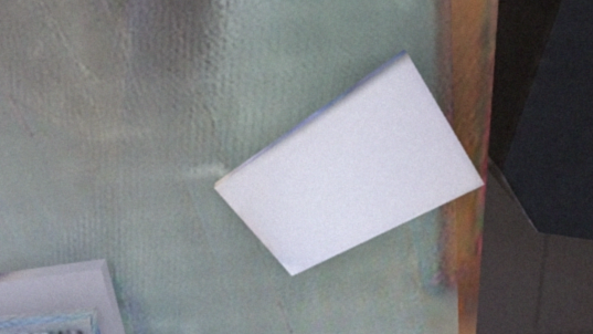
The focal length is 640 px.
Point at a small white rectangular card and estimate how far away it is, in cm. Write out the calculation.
Pixel: (319, 210)
Edge pixels: (251, 230), (444, 116)
Span in pixels = √((444 − 251)² + (230 − 116)²) = 224 px
Physical span ≈ 4.8 cm
Depth = focal length × physical span ÷ span in pixels = 640 × 4.8 ÷ 224 = 13.7 cm
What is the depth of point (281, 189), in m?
0.139
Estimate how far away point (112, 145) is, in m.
0.139
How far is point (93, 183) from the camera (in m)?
0.143
